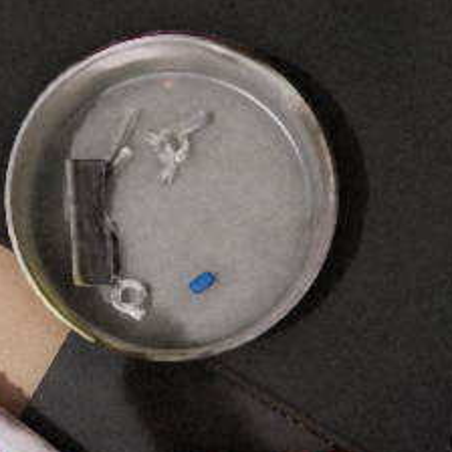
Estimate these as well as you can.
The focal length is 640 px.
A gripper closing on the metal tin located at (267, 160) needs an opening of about 89 millimetres.
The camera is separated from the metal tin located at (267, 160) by 188 millimetres.
